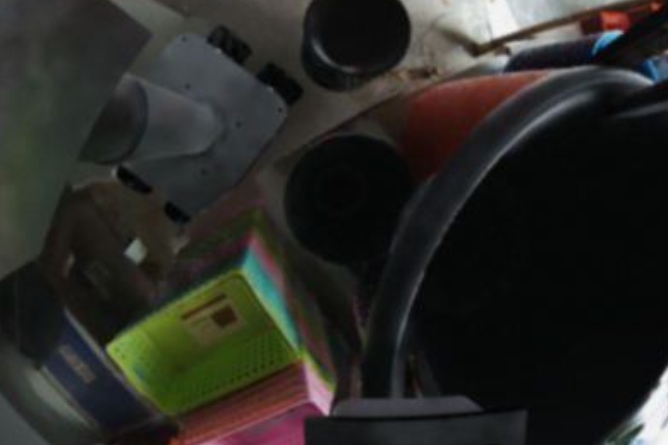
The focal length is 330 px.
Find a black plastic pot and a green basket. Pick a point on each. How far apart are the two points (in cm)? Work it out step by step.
Black plastic pot: pixel (352, 222), depth ≈ 90.0 cm
Green basket: pixel (212, 325), depth ≈ 49.5 cm
Gap across the image ≈ 29.6 cm
Depth gap = 90.0 − 49.5 = 40.5 cm
Total distance = √(gap across the image² + depth gap²) = √(29.6² + 40.5²) = 50.2 cm
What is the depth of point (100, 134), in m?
0.300
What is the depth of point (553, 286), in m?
0.324
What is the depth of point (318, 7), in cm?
73.5
